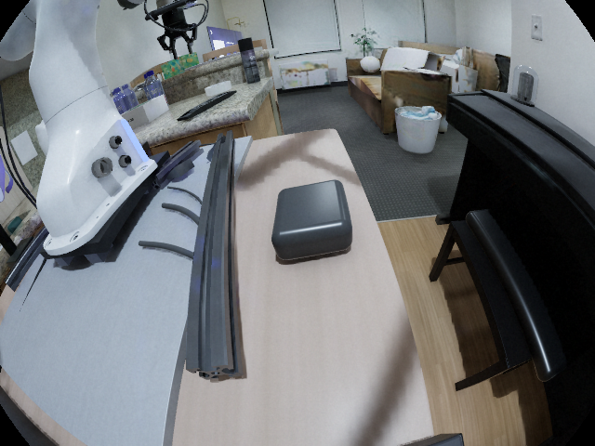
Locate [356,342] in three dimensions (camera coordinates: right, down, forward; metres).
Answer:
(0.036, 0.074, 0.133)

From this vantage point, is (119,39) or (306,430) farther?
(119,39)

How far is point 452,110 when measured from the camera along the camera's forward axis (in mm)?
781

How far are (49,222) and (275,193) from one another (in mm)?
289

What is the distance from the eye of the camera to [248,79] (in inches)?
29.08

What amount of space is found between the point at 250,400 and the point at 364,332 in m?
0.08

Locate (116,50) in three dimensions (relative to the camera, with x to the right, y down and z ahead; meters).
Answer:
(-1.373, -1.310, 1.111)

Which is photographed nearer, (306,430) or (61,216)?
(306,430)

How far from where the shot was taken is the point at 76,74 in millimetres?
162

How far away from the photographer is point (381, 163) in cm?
183.0

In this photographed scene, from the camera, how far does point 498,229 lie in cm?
65.0

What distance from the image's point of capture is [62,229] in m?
0.18

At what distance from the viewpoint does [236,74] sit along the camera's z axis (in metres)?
0.81

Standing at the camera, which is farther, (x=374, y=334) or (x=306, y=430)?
(x=374, y=334)

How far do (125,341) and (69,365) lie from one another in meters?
0.08

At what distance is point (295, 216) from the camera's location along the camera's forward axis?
182mm

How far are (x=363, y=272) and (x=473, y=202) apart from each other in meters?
1.39
